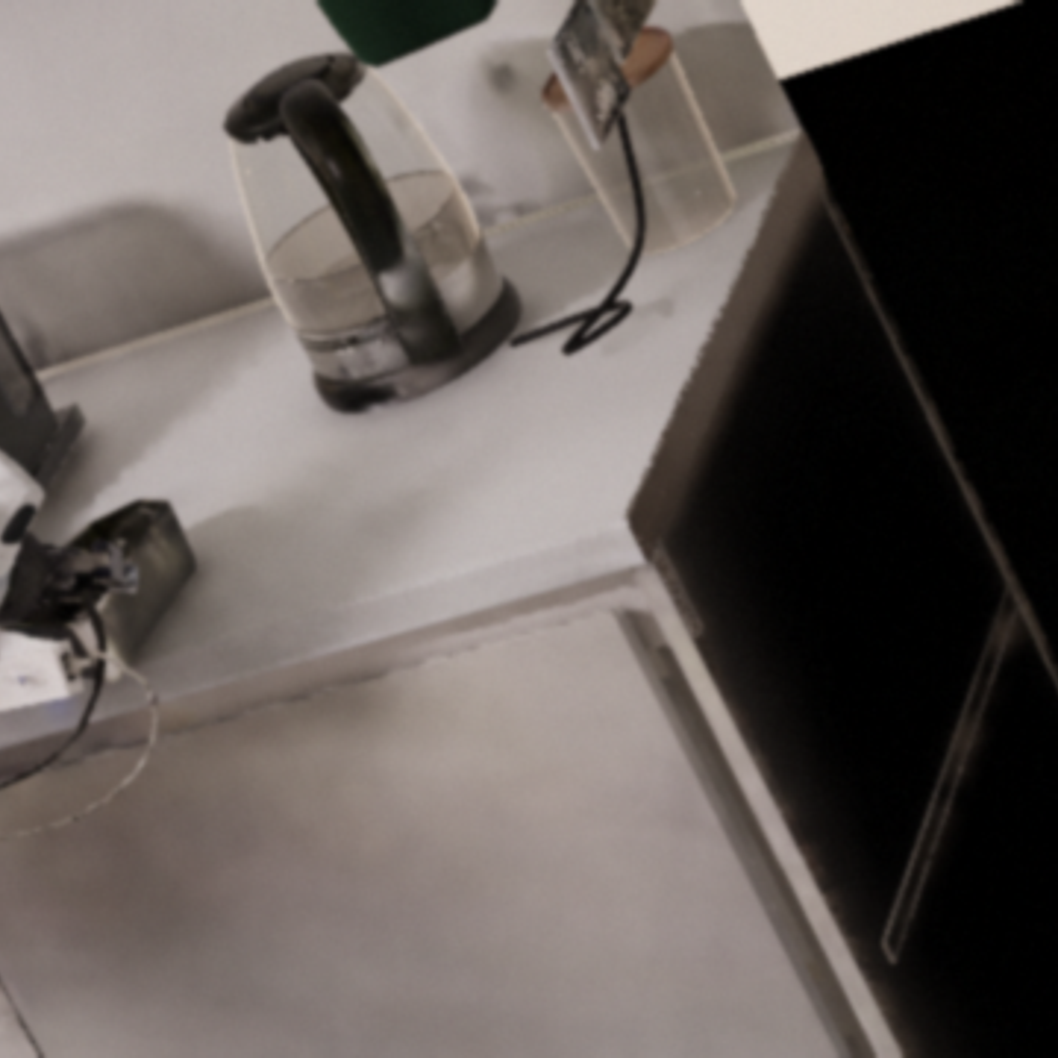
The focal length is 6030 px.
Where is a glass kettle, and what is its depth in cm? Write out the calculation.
Location: (365, 301)
Edge pixels: (280, 67), (440, 387)
Apparent size = √((440 − 280)² + (387 − 67)²) = 358 px
Actual size ≈ 26.2 cm
Depth = focal length × actual size / apparent size = 6030 × 26.2 / 358 = 441.3 cm
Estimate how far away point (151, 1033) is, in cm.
441.0
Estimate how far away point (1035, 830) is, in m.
4.572
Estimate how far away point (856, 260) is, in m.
4.549
